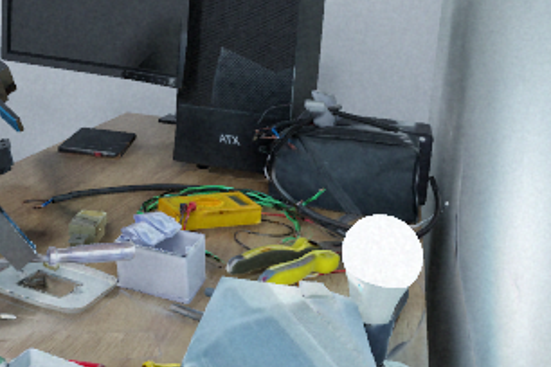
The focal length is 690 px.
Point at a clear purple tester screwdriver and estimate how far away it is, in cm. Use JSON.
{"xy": [126, 247], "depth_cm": 63.9}
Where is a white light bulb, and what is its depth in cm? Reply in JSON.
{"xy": [391, 265], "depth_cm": 52.3}
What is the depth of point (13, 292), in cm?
70.7
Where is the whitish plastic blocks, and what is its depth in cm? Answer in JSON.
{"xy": [155, 223], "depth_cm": 74.7}
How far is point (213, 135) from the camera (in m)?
1.153
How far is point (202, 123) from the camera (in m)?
1.156
